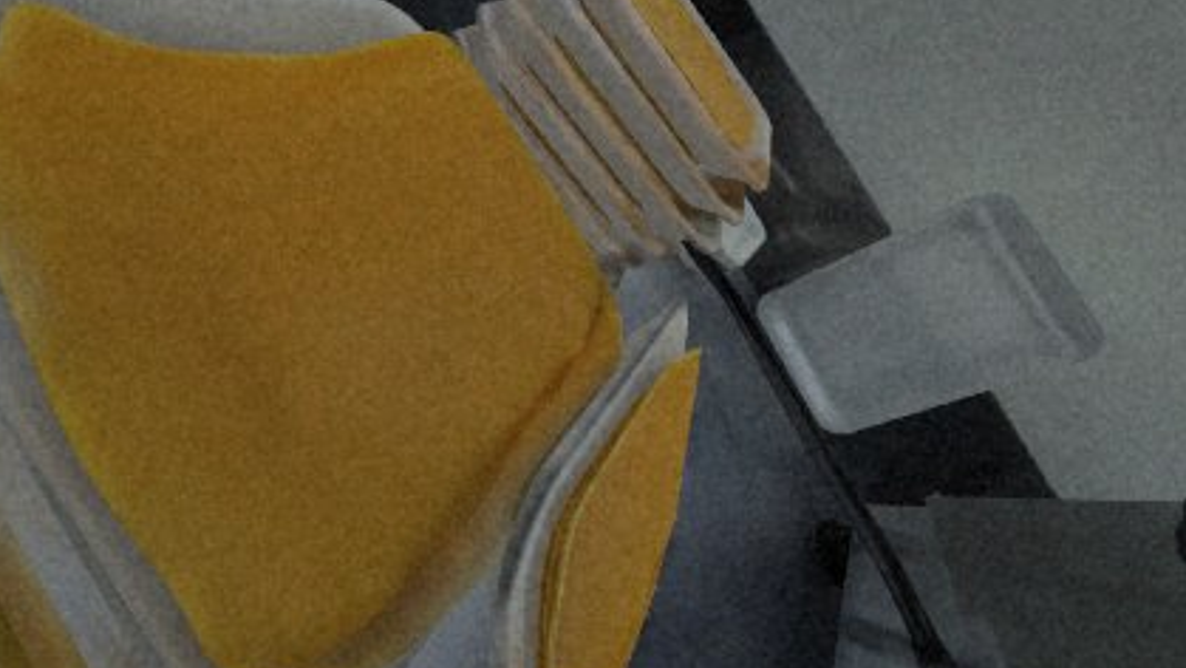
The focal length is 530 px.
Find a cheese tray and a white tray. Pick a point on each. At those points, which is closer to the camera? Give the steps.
Cheese tray: pixel (615, 519), depth ≈ 17.6 cm
White tray: pixel (963, 270), depth ≈ 43.4 cm
Depths: 17.6 < 43.4
Answer: cheese tray
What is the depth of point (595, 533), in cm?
15.6
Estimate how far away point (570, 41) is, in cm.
20.1
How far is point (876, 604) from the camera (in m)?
0.280
